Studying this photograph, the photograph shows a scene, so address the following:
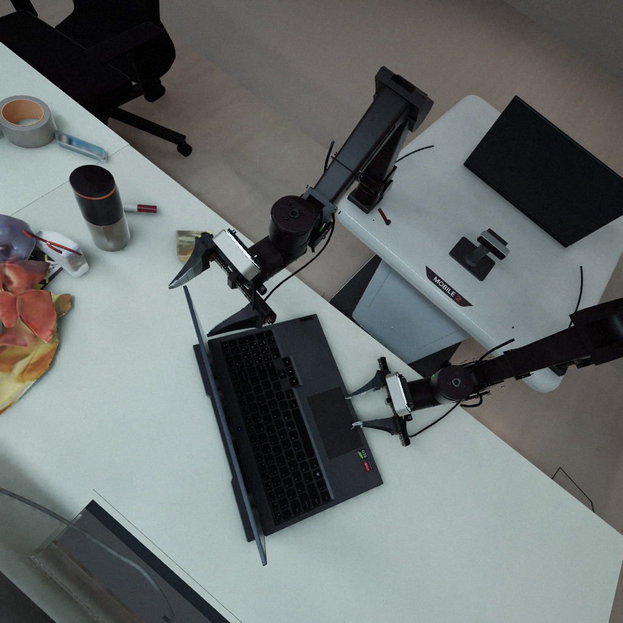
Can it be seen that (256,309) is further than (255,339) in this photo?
No

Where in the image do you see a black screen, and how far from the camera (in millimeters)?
(542, 179), 1067 millimeters

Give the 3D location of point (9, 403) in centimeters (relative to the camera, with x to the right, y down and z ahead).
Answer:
(-49.6, 15.2, 67.7)

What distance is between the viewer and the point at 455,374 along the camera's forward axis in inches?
28.56

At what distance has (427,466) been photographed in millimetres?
814

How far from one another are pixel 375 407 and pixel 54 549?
58.4 cm

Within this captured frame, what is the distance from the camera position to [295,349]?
32.53 inches

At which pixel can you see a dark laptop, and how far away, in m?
[263, 424], 0.749 m

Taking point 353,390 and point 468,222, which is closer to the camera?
point 353,390

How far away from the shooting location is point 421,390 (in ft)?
2.551

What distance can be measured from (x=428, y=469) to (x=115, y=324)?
0.667 metres

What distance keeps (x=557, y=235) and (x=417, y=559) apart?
3.067 feet

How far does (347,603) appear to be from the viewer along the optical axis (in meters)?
0.682

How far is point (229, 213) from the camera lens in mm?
1850

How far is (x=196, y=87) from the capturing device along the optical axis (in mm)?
2126

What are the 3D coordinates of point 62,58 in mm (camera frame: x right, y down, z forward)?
(-841, -853, 1391)

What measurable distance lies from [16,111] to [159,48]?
75.5 centimetres

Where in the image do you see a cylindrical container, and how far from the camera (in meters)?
[106, 219], 0.745 meters

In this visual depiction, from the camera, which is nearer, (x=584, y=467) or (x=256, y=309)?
(x=256, y=309)

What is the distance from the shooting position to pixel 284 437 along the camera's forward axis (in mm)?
749
